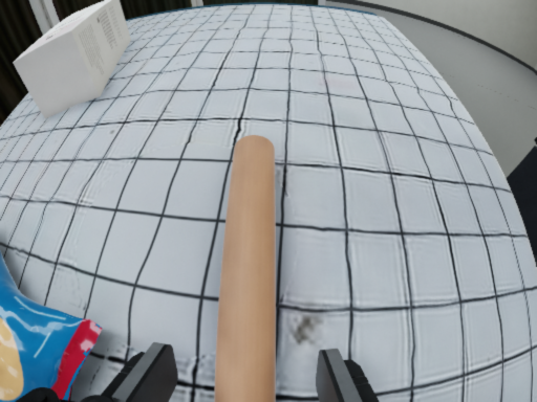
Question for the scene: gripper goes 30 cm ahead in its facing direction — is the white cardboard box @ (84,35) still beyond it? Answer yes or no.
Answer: No
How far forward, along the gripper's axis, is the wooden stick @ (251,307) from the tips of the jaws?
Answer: The wooden stick @ (251,307): 1.5 cm.
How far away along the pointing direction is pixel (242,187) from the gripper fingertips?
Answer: 5.0 cm more.
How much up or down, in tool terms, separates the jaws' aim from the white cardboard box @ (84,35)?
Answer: Nudge it 24.8 cm up.
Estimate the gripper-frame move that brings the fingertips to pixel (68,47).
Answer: Pixel (68,47) is 20.1 cm to the left, 22.5 cm up and 9.8 cm forward.
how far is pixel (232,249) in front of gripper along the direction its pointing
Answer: 3.2 cm along the approach axis.
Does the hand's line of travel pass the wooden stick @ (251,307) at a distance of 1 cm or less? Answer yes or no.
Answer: No
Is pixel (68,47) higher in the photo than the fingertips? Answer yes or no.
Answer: Yes.
